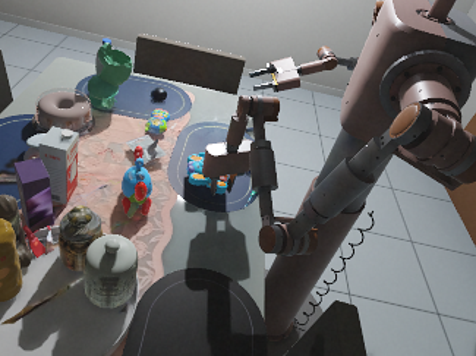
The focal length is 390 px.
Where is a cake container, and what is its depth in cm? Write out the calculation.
Pixel: (57, 113)
Edge pixels: (35, 109), (90, 109)
Span in pixels = 90 − 35 = 55 px
True span ≈ 16.7 cm
Distance from the camera = focal length × true span / span in pixels = 390 × 16.7 / 55 = 118.4 cm
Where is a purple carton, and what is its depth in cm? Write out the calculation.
Pixel: (35, 176)
Edge pixels: (19, 197), (50, 191)
Span in pixels = √((50 − 19)² + (197 − 191)²) = 32 px
True span ≈ 7.4 cm
Distance from the camera = focal length × true span / span in pixels = 390 × 7.4 / 32 = 90.2 cm
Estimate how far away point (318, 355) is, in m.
0.822
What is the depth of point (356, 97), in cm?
95.0
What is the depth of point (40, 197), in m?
0.925
